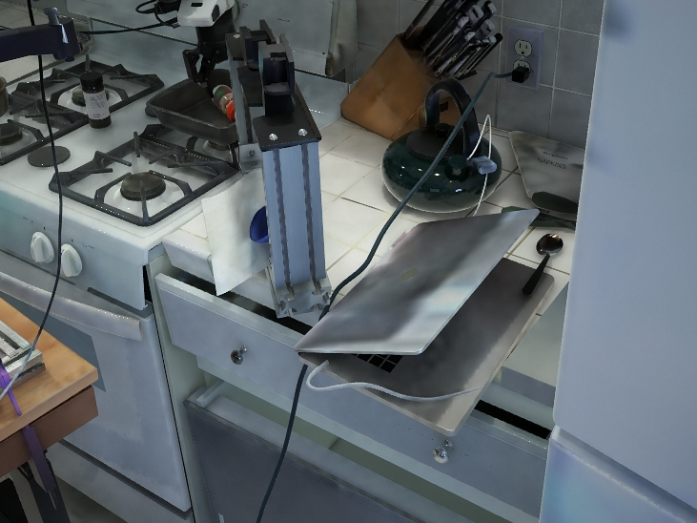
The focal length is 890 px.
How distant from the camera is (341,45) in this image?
5.659 feet

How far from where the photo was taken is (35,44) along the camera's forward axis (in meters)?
0.894

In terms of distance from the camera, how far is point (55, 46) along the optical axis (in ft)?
2.980

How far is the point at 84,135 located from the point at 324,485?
860mm

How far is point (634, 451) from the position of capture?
2.576 feet

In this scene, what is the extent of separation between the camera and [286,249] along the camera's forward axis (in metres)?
1.255

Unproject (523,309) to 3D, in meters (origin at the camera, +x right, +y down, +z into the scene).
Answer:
(0.249, 0.068, 1.260)

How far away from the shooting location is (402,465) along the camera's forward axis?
1.433 metres

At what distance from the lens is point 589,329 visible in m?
0.750

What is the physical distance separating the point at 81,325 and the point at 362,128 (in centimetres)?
66.0

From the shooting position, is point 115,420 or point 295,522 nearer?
point 295,522

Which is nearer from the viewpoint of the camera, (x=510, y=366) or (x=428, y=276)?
(x=510, y=366)

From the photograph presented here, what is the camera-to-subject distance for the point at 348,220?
1485 mm

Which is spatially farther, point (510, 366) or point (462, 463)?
point (462, 463)

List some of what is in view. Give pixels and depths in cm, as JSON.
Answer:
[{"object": "grey laptop", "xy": [426, 285], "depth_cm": 119.7}, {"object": "burner grate", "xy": [181, 158], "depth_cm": 169.8}, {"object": "metal stand", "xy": [304, 275], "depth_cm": 127.4}]

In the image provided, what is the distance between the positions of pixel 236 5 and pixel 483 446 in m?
1.060

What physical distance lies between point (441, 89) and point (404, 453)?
58.9 centimetres

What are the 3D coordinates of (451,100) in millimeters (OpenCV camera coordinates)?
(192, -300, 1658)
